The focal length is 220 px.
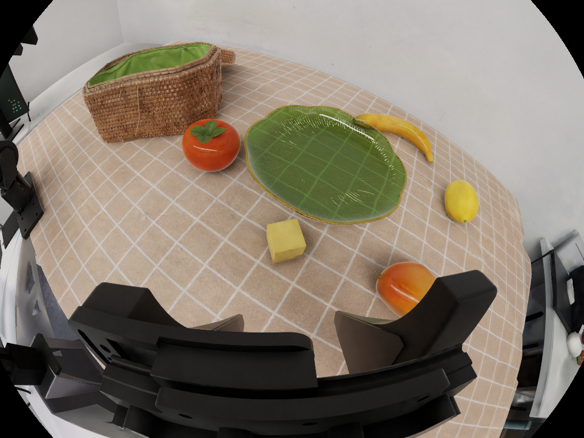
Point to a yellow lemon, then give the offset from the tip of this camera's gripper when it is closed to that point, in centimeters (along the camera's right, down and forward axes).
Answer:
[463,195], offset (28.5, -10.9, 14.2)

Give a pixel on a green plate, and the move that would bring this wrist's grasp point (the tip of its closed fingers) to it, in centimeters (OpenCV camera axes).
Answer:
(317, 154), offset (4.4, -17.6, 19.9)

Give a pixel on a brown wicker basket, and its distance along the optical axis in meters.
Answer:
[127, 110], 0.265 meters

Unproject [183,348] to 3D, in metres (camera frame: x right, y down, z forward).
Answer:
(-0.020, 0.024, 0.033)

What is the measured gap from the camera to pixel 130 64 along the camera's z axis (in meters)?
0.301

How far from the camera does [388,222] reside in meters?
0.308

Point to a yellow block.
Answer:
[282,235]

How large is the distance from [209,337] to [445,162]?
0.555 m

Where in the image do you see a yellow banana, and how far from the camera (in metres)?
(399, 129), 0.410 metres

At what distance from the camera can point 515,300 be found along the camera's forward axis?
10.41 inches

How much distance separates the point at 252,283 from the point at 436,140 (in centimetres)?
54.4

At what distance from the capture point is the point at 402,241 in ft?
0.963

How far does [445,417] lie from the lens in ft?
0.074

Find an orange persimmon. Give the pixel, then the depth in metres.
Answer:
(218,135), 0.267 metres

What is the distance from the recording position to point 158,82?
0.792 ft

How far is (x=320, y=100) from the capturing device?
0.452m

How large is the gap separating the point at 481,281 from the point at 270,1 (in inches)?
30.64

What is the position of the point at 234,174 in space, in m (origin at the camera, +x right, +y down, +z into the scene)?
(-0.082, -0.064, 0.309)

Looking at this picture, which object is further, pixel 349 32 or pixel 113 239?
pixel 349 32

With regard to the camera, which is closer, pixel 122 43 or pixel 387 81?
pixel 387 81

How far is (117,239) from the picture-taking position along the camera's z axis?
23.2cm

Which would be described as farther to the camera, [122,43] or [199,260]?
[122,43]

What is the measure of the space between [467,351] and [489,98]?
570 millimetres
